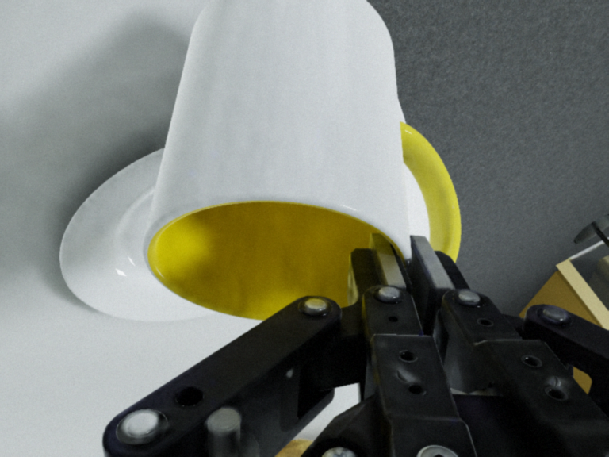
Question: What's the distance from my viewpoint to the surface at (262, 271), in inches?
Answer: approx. 7.8 in

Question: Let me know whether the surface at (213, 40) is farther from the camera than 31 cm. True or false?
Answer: false

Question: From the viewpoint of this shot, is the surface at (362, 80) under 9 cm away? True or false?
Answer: false

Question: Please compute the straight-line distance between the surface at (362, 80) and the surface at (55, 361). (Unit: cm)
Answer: approx. 36.7 cm

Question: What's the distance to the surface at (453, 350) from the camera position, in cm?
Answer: approx. 11.6 cm

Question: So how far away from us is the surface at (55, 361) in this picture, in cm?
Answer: approx. 41.1 cm

